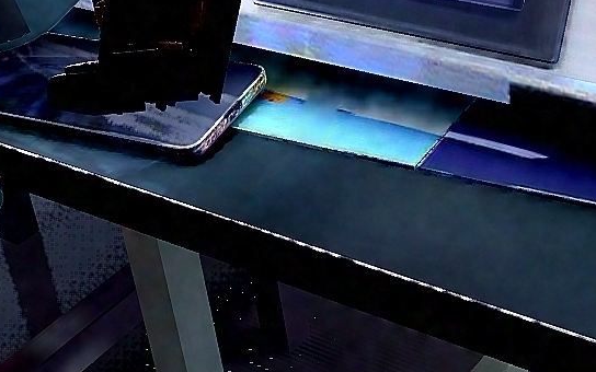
Operator: What is the true 3D distance from point (43,274) to point (591,179)? In cm, please. Answer in JSON.
Robot: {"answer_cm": 133.2}
Operator: Is point (339,307) nearer to the camera than point (540,293), or the other way round? Answer in JSON.
Robot: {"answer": "point (540,293)"}
Operator: Work out how far point (540,293) is from point (367,234). In cm, please. Answer in JSON.
Robot: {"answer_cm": 7.6}
Operator: Find the distance between point (566,24) and the camera. In cm, please. Answer in JSON.
Robot: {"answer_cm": 50.6}
Operator: How far does the camera sit from point (43,274)? In cm, please. Answer in JSON.
Robot: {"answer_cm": 177.6}
Operator: quick q: point (191,82) under 30 cm from the cam? Answer in JSON.
Robot: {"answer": false}
Operator: Estimate the camera's range to point (591,179). In cm, please. Answer in JSON.
Robot: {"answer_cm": 52.8}
Operator: Say whether point (367,234) is located less than 26 cm from the camera that shot this. Answer in JSON.
Robot: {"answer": false}
